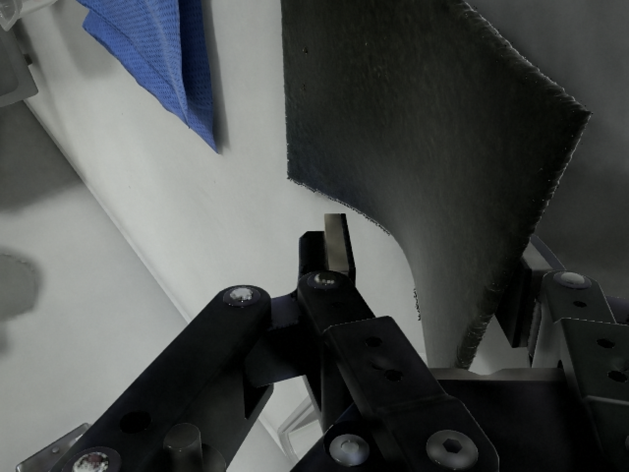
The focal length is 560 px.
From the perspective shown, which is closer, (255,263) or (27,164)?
(255,263)

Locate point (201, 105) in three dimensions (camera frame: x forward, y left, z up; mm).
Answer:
(343, 69, 80)

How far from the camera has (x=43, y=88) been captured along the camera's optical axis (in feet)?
2.906

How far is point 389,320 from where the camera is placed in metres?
0.099

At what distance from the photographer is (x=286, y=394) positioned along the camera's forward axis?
515 millimetres

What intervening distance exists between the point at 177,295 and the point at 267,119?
505 mm

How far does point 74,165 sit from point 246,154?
774 millimetres

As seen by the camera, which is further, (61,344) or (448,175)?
(61,344)

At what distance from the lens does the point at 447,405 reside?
0.077 m

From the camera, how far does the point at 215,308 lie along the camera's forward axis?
4.45 inches

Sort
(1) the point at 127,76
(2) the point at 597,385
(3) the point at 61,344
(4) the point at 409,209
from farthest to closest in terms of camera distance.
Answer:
(3) the point at 61,344, (1) the point at 127,76, (4) the point at 409,209, (2) the point at 597,385

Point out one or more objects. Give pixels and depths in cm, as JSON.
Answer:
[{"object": "blue folded cloth", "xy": [173, 67], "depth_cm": 32.8}, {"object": "black cloth", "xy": [403, 149], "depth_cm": 18.6}]

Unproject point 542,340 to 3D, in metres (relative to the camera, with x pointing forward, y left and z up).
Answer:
(0.118, -0.048, -0.022)

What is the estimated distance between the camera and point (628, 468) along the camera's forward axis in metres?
0.068

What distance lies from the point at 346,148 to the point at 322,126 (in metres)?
0.015

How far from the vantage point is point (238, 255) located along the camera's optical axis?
1.443 ft

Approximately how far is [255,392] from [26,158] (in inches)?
41.48

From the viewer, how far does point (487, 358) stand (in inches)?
8.88
